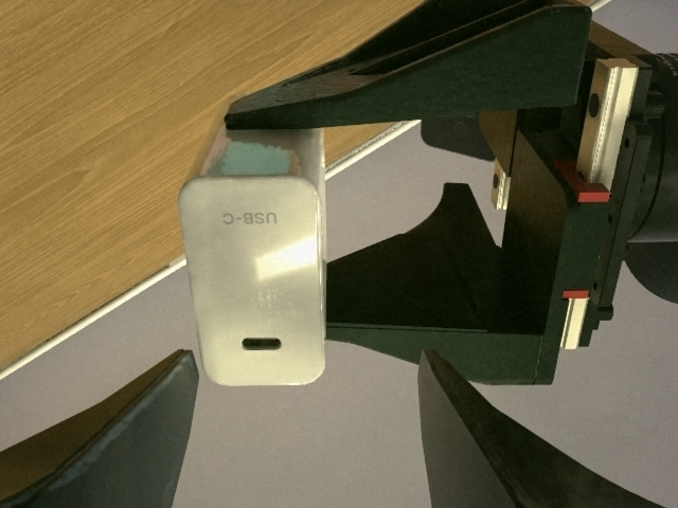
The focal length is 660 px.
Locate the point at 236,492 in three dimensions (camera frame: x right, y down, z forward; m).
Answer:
(-0.104, 0.243, 0.670)

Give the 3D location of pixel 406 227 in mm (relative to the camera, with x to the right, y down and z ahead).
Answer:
(72, -29, 707)

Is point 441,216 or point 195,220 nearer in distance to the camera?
point 195,220

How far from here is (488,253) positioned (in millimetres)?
215

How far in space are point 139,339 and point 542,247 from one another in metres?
0.616

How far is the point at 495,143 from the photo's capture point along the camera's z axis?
0.742 feet

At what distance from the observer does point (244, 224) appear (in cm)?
13.0

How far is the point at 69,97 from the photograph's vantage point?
40.5cm

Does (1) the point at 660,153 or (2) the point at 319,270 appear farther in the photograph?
(1) the point at 660,153

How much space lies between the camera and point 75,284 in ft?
2.061

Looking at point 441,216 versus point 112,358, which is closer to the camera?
point 441,216

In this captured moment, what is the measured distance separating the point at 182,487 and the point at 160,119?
1.303 feet

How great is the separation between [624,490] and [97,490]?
0.232 feet

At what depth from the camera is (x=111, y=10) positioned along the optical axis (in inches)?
14.30

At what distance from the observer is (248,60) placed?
471 mm

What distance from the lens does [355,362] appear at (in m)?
0.682

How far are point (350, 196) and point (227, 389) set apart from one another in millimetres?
247
